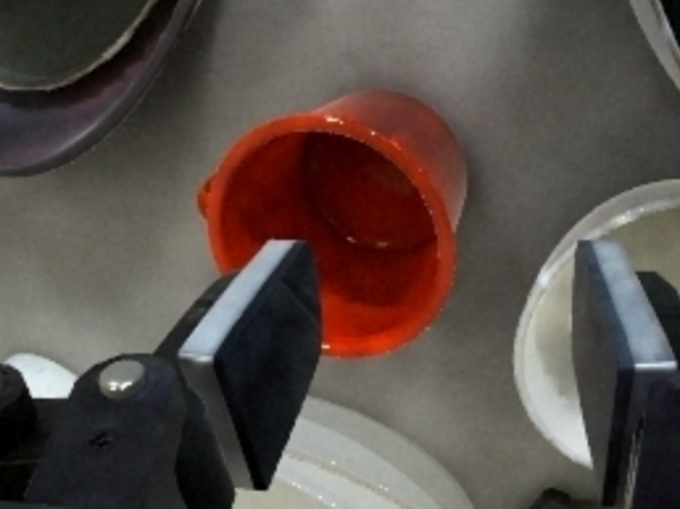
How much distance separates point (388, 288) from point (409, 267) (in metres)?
0.017

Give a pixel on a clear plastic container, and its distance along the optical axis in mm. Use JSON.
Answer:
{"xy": [349, 452], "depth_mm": 307}

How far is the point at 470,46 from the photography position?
0.240 meters

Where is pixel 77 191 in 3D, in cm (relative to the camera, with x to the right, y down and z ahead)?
(-16.0, -3.3, 34.9)

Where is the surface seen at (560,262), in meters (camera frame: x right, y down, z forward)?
(0.071, 0.003, 0.189)

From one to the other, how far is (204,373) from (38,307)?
1.304 feet

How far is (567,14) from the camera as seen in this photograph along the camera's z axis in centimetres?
22.1

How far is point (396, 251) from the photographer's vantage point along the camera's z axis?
11.33 inches

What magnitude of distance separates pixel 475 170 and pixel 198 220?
5.94 inches

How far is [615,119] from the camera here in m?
0.233

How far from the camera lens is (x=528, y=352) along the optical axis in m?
0.218

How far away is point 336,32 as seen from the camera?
25.7cm

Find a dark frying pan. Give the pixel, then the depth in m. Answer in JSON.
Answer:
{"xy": [22, 146], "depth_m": 0.299}

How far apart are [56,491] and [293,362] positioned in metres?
0.046

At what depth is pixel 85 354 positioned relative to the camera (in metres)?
0.412

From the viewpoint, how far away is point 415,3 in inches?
9.46
